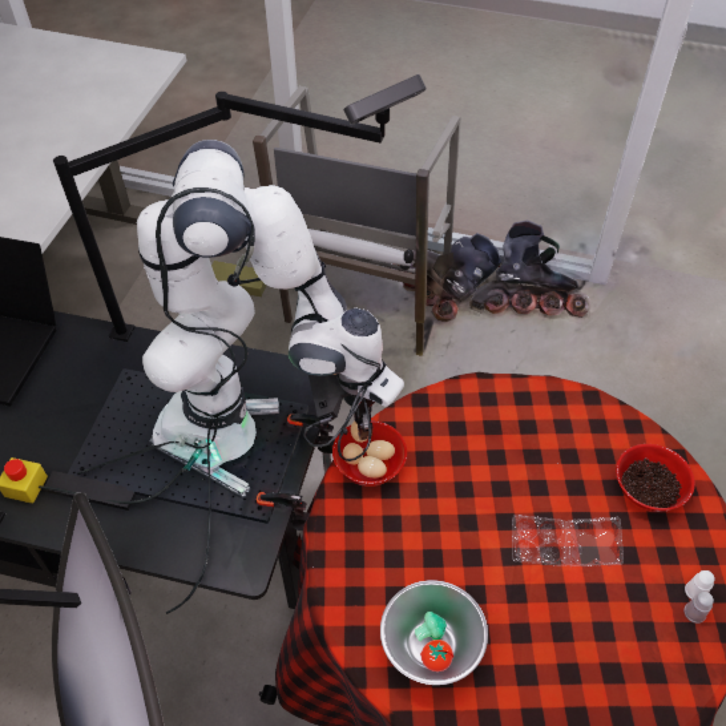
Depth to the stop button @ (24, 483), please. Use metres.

Approximately 1.81 m.

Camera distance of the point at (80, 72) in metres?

Approximately 2.89 m.

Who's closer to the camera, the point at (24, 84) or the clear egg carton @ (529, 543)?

The clear egg carton @ (529, 543).

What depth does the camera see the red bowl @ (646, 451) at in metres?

Approximately 1.88 m.

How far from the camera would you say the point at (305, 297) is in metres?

Approximately 1.68 m.

